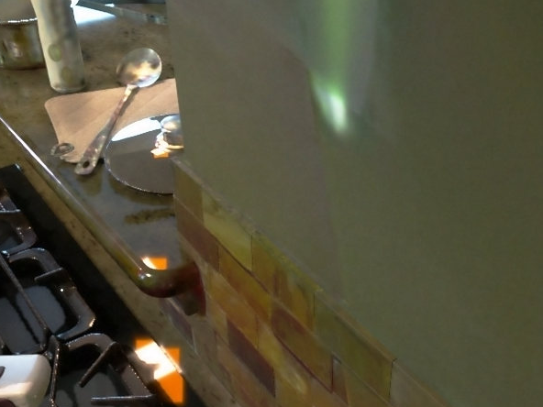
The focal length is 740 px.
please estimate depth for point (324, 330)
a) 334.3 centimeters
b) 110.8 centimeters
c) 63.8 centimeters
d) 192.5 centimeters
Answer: c
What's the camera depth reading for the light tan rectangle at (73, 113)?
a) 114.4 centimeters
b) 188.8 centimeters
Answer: a
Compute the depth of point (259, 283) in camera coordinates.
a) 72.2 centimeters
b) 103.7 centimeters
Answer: a
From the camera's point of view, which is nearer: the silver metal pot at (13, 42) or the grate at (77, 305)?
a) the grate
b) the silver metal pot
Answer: a
